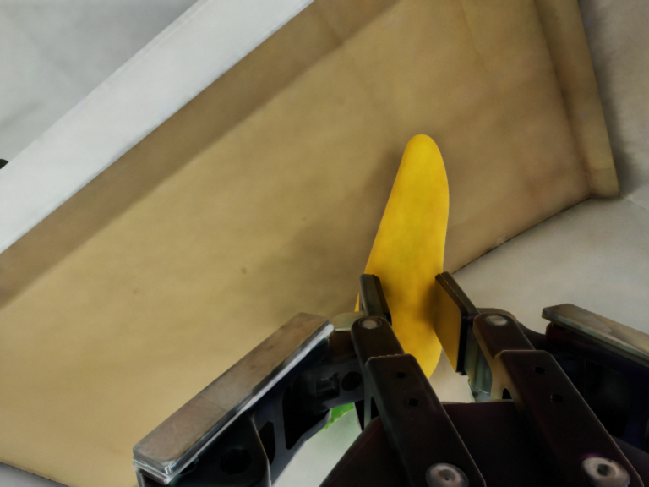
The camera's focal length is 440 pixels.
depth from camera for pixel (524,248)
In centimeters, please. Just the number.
21.3
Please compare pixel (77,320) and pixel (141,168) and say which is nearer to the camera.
pixel (141,168)
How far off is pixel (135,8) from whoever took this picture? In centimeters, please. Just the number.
54.8
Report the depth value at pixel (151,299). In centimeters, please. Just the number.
18.8
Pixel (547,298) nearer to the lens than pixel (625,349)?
No
